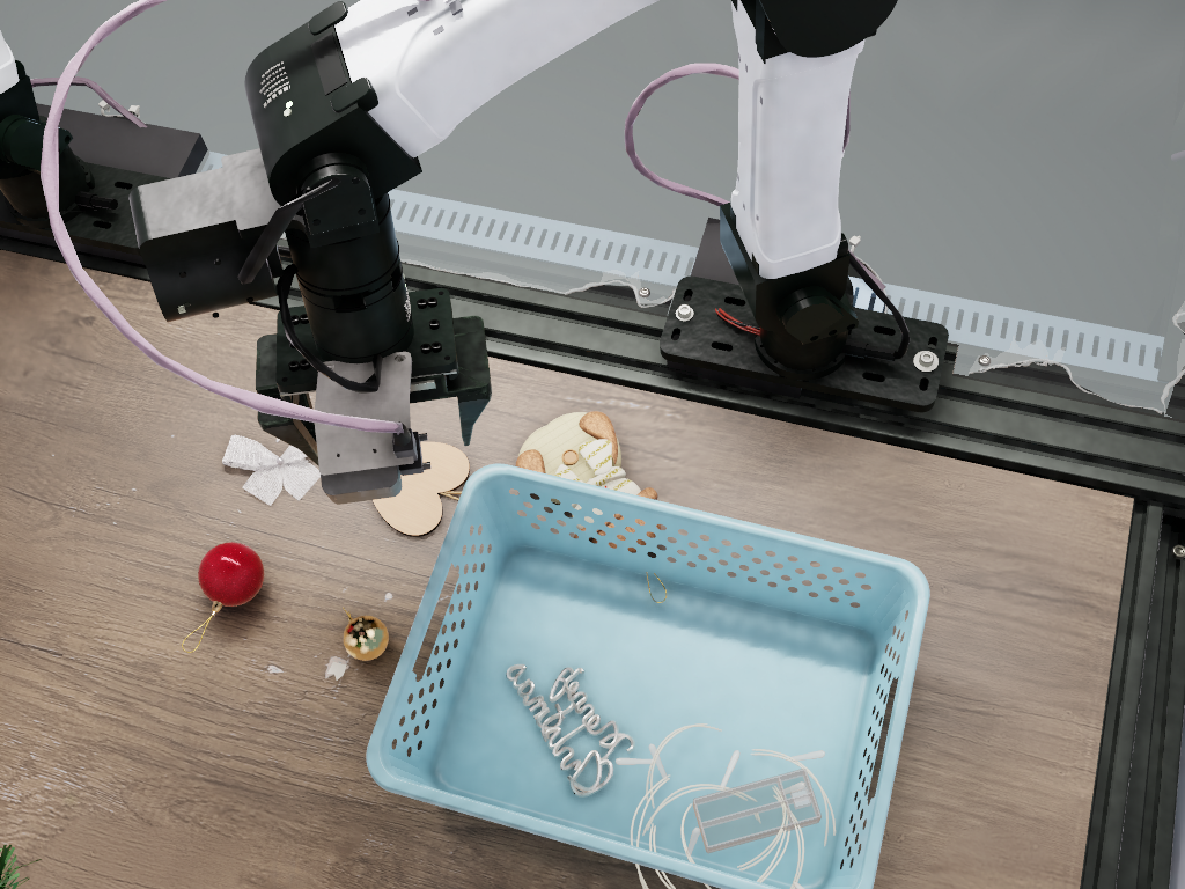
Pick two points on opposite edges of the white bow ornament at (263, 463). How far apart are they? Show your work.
Real span: about 7.0 cm
Edges: (229, 442), (306, 491)
Span in the image = sqrt((306 - 229)^2 + (491 - 442)^2) = 91 px
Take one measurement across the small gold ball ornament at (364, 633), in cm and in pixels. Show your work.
Real span: about 3.0 cm
Edges: (343, 634), (388, 633)
Span in the image = sqrt((388 - 343)^2 + (634 - 633)^2) = 45 px
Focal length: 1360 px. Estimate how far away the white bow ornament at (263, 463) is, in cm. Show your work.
Depth = focal length * real span / span in the image = 1360 * 7.0 / 91 = 104.6 cm
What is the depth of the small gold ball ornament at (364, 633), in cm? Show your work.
Depth = focal length * real span / span in the image = 1360 * 3.0 / 45 = 90.7 cm
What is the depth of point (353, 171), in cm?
63.1
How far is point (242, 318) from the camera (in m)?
1.062
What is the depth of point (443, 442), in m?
0.998
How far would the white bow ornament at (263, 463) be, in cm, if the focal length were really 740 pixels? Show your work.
Depth = focal length * real span / span in the image = 740 * 7.0 / 91 = 56.9 cm
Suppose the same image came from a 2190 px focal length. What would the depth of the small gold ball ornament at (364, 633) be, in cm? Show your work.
Depth = focal length * real span / span in the image = 2190 * 3.0 / 45 = 146.0 cm
